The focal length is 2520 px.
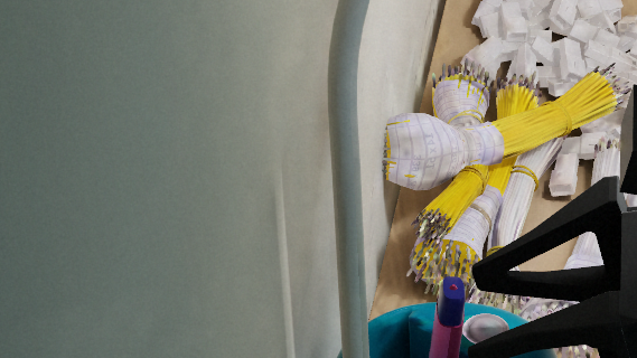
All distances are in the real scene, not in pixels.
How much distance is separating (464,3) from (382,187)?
0.212m

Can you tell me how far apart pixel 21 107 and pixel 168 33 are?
16.7cm

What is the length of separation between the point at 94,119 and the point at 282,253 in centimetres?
34.1

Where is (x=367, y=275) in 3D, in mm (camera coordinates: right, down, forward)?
(26, 51, 1320)

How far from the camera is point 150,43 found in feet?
2.558

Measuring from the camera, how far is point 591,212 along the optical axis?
112.0 centimetres

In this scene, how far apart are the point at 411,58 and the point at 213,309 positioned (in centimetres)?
54.1

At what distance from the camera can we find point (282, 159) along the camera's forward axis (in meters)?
1.034

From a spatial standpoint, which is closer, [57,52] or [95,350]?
[57,52]

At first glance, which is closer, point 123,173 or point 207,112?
point 123,173

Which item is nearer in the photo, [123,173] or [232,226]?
[123,173]

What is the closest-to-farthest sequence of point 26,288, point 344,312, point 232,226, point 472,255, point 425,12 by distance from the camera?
point 26,288 < point 232,226 < point 344,312 < point 472,255 < point 425,12

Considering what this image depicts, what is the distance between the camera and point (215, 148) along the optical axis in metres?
0.893

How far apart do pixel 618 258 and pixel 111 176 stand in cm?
44.3

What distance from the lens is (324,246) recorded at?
45.79 inches

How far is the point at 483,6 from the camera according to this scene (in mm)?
1496

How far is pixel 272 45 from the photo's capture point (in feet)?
3.248

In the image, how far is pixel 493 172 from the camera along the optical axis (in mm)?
1377

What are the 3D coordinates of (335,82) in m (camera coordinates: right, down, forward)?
(0.007, -0.038, 0.992)

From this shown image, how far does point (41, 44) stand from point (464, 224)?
0.698m

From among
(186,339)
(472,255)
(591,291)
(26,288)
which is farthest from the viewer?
(472,255)

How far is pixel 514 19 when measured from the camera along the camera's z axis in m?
1.476

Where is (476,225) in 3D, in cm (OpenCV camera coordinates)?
(8.4, 2.5, 134.1)
